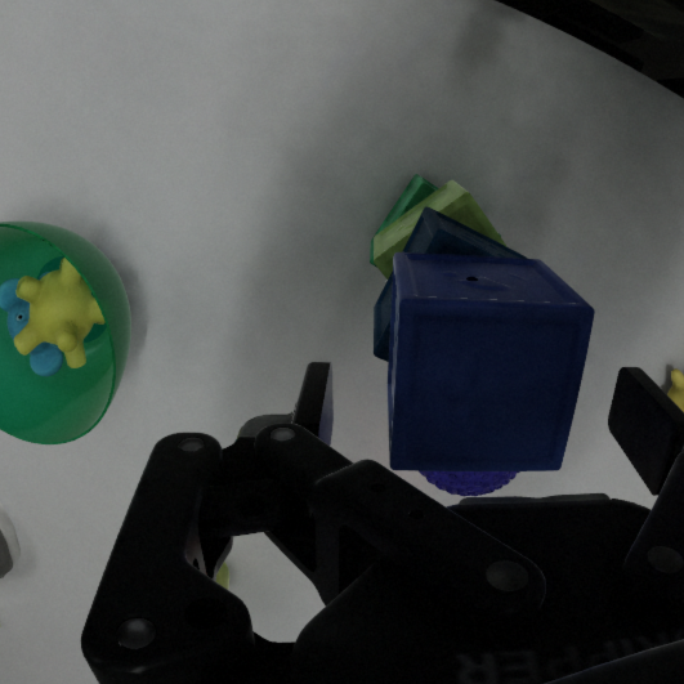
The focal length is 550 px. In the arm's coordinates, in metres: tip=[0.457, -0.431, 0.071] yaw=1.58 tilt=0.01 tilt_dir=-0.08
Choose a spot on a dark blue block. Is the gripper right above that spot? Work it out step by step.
Dark blue block: at (434, 231)
Where the gripper would land: (457, 334)
Offset right in the image: about -0.011 m
Offset up in the image: about 0.037 m
Image right, in the arm's axes = (cos(yaw), sin(yaw)) = (cos(1.58), sin(1.58)) = (-0.009, 1.000)
Image up, in the arm's axes = (-sin(yaw), cos(yaw)) = (-1.000, -0.009)
Move = offset right * image right + offset up * image up = -0.011 * (-0.009, 1.000) + 0.037 * (-1.000, -0.009) = (-0.037, -0.011) m
Goal = tip + move = (0.457, -0.431) + (-0.037, -0.011) = (0.420, -0.442) m
Distance to move = sqrt((-0.037)^2 + (-0.011)^2) = 0.039 m
Lined up (within 0.02 m)? 0.039 >= 0.02, so no
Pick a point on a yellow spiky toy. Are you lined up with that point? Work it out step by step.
Yellow spiky toy: at (65, 314)
Where the gripper would land: (457, 334)
Offset right in the image: about -0.218 m
Offset up in the image: about -0.031 m (measured parallel to the ground, though from here the point appears above the landing spot)
Image right, in the arm's axes = (cos(yaw), sin(yaw)) = (cos(1.58), sin(1.58)) = (-0.009, 1.000)
Image up, in the arm's axes = (-sin(yaw), cos(yaw)) = (-1.000, -0.009)
Move = offset right * image right + offset up * image up = -0.218 * (-0.009, 1.000) + (-0.031) * (-1.000, -0.009) = (0.033, -0.218) m
Goal = tip + move = (0.457, -0.431) + (0.033, -0.218) = (0.490, -0.649) m
Distance to move = sqrt(0.033^2 + (-0.218)^2) = 0.220 m
Lined up (within 0.02 m)? 0.220 >= 0.02, so no
